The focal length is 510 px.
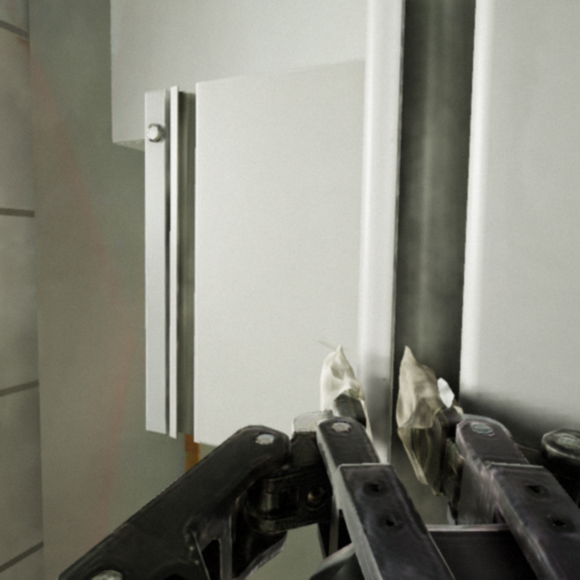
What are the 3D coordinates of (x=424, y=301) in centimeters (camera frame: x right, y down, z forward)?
(4.6, 0.4, 17.3)

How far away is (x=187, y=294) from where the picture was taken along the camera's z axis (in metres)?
0.563

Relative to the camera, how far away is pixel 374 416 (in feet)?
0.547

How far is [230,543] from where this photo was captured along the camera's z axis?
0.329ft

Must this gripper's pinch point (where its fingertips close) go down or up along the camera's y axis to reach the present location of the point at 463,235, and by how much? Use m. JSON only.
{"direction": "up", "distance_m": 0.050}

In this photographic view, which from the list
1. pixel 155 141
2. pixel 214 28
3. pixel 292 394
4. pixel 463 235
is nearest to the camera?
pixel 463 235

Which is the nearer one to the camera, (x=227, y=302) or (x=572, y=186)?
(x=572, y=186)

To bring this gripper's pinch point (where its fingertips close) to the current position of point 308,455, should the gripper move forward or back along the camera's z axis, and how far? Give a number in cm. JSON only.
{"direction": "back", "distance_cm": 5.4}

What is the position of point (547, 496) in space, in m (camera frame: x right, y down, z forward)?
(0.047, 0.037, 0.092)

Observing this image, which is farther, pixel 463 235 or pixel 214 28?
pixel 214 28

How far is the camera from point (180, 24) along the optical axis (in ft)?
3.693

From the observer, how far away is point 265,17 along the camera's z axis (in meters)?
1.039

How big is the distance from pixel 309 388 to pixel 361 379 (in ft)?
1.068

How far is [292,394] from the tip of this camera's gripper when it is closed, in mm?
332

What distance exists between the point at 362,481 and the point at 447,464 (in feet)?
0.158

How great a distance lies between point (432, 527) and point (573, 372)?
0.074 meters

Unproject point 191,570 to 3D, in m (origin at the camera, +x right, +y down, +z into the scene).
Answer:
(-0.015, 0.043, 0.077)

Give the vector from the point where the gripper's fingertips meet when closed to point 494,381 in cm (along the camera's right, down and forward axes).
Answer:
(3.3, -0.5, -2.3)

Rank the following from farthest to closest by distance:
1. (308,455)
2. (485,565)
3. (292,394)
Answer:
(292,394), (308,455), (485,565)

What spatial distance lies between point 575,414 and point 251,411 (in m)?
0.404

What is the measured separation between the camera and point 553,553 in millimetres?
78

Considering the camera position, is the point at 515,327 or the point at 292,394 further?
the point at 292,394

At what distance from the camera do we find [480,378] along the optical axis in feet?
0.497

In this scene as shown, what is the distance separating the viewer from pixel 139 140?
3.924 feet

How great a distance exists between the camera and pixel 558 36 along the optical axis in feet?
0.452

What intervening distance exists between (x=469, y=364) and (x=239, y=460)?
8.1cm

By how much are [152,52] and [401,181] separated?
1165mm
